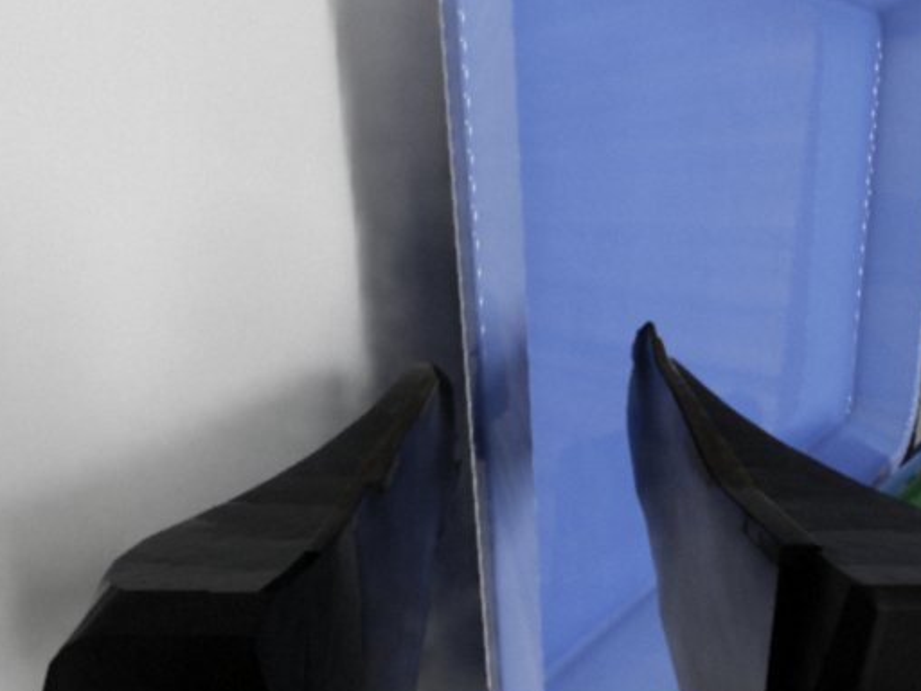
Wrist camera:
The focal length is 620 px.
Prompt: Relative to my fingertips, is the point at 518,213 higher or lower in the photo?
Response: higher

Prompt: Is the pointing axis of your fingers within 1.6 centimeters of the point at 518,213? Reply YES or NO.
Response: NO

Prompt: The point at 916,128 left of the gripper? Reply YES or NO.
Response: NO

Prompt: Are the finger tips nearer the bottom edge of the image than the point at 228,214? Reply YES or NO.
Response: YES

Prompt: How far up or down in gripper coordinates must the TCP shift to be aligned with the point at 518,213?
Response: 3.2 centimeters up

